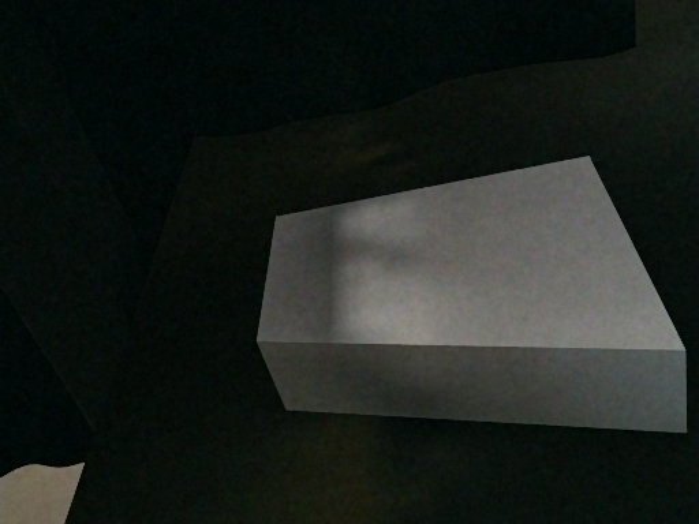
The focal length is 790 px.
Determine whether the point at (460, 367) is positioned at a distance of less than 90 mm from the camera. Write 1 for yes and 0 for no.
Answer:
0
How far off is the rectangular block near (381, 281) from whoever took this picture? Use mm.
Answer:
244
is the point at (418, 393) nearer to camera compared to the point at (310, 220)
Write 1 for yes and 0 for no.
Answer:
1
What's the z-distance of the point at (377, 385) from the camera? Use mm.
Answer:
232
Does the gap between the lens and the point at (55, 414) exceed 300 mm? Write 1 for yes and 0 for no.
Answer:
1
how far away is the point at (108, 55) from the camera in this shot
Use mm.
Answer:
435
